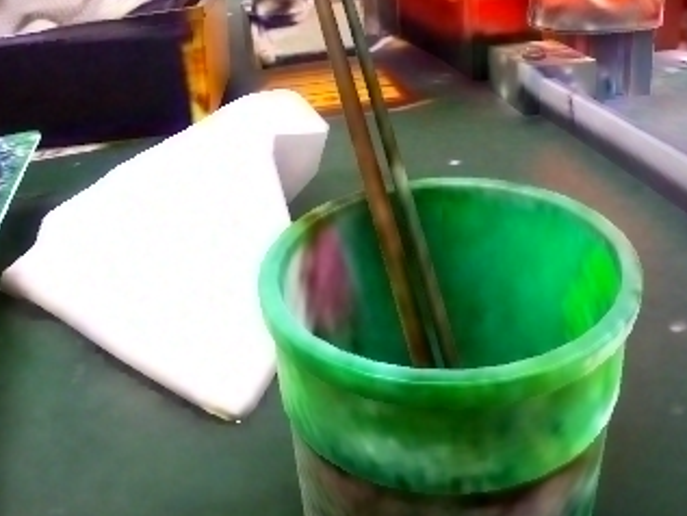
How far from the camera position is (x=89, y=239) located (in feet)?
0.73

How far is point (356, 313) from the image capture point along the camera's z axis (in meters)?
0.13

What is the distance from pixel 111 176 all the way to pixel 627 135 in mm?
220

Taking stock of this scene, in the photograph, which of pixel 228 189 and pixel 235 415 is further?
pixel 228 189

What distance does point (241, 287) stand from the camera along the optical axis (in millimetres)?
206

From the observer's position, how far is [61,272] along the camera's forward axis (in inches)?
8.56

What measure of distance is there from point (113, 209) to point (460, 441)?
7.17 inches

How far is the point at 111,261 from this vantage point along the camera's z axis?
21.3cm

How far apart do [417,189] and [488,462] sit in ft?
0.18

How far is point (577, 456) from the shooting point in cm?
9.2

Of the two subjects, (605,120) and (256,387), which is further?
(605,120)

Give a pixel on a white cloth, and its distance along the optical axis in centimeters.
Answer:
[226,191], 22.4 centimeters

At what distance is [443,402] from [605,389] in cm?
2.7

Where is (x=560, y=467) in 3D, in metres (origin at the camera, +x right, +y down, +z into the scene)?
(0.030, 0.030, 0.090)

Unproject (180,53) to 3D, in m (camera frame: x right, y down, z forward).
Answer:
(-0.087, -0.108, 0.344)

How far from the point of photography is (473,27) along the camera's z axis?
0.40m

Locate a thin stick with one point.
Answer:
(443, 321)

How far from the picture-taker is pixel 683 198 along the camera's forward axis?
9.66 inches

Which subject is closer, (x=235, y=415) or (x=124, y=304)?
(x=235, y=415)
